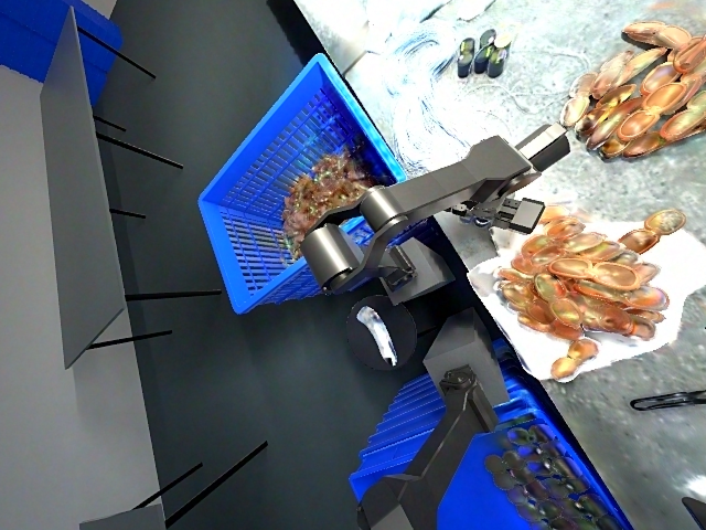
Please report the distance between the lens and the point at x=660, y=295.

34.3 cm

depth from camera for the point at x=400, y=289

63.4 cm

The point at x=560, y=448 nearer to the lens than the large blue crate at x=255, y=144? Yes or no?

Yes

Which one is more distant from the lens: the point at x=458, y=151 or the point at x=334, y=414?

The point at x=334, y=414

From where the camera sits, does the point at x=619, y=443 lie nearer than the point at x=264, y=341? Yes or no?

Yes

